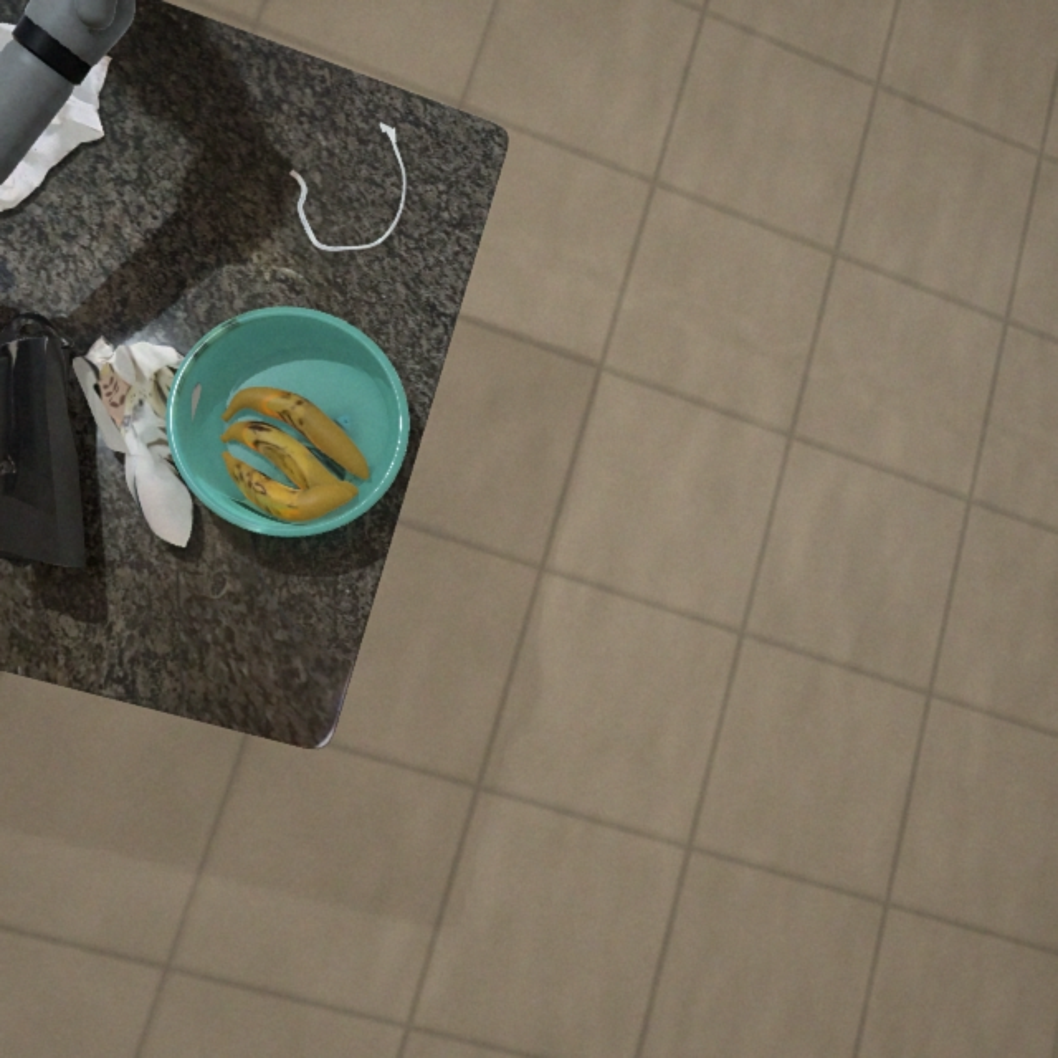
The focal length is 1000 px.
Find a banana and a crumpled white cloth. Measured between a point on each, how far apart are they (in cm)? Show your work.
Banana: at (329, 443), depth ≈ 115.8 cm
Crumpled white cloth: at (123, 392), depth ≈ 111.4 cm
Gap across the image ≈ 22.9 cm
Depth gap = 115.8 - 111.4 = 4.4 cm
Straight-line distance = √(gap across the image² + depth gap²) = √(22.9² + 4.4²) = 23.3 cm
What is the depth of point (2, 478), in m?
0.989
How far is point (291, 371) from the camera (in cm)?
119.3
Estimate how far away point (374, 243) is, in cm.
123.7
